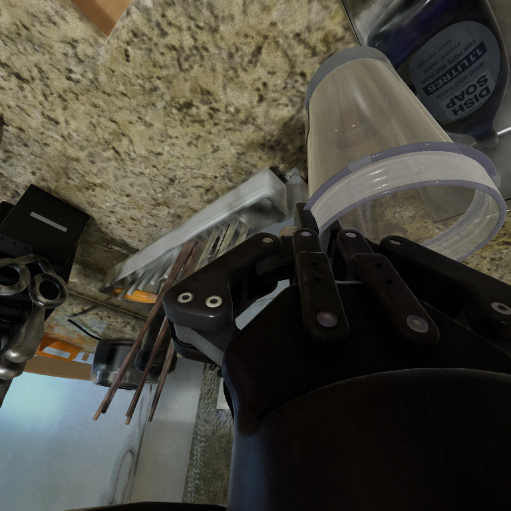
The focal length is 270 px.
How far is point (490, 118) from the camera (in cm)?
39.7
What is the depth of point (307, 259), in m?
0.10
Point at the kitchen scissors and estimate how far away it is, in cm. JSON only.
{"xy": [49, 273], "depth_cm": 38.7}
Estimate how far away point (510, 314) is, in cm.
8.4
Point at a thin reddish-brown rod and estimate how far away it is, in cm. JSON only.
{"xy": [155, 309], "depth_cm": 35.7}
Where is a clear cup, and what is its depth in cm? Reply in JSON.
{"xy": [360, 164], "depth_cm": 12.4}
